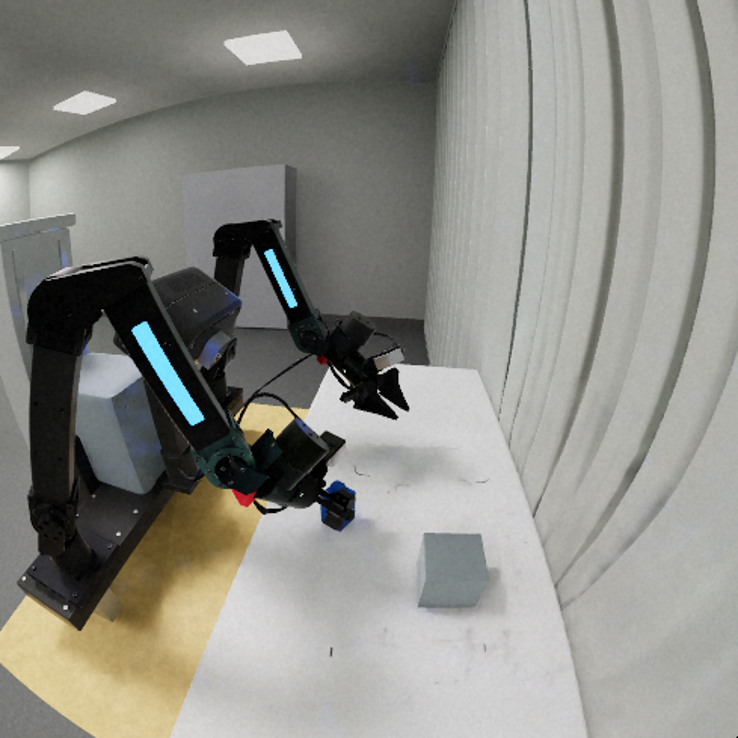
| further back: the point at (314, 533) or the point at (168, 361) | The point at (314, 533). |
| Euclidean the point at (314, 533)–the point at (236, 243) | 0.546 metres. |
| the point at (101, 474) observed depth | 0.498 metres. |
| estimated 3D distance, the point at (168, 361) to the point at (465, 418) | 0.817 metres. |
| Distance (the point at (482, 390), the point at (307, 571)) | 0.811 metres. |
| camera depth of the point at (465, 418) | 0.972 metres. |
